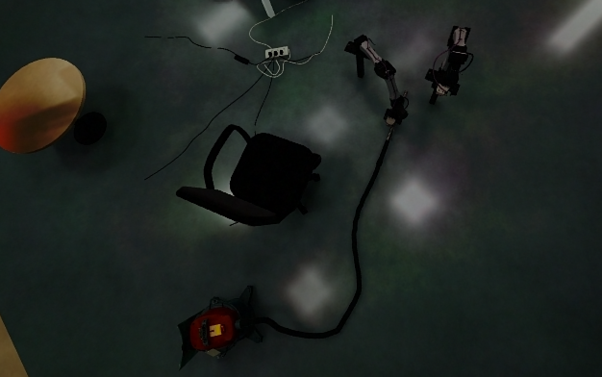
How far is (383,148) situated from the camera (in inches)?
89.45

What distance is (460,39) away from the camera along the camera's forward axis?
4.787 ft

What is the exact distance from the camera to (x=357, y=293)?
6.879 feet

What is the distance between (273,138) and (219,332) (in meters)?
1.216

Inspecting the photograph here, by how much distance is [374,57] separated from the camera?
196.1 cm

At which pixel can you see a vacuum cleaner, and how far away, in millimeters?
(211, 325), 1887 millimeters

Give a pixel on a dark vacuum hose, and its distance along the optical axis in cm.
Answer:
(250, 322), 190.1 cm

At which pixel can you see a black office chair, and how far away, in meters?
[260, 179], 1.972 meters

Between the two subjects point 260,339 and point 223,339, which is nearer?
point 223,339

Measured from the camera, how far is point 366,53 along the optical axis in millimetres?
2005

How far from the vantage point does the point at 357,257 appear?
7.050ft

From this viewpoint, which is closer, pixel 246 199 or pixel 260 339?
pixel 246 199

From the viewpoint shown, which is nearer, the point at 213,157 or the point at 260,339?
the point at 213,157

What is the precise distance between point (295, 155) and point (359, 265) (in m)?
0.894

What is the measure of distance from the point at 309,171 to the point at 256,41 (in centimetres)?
170.7

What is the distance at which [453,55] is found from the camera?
1.429 m

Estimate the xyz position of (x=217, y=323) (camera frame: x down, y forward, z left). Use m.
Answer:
(0.794, 1.885, 0.487)

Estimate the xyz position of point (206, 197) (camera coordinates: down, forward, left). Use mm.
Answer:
(42, 1505, 451)

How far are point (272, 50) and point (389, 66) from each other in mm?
1204

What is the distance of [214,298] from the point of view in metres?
2.267
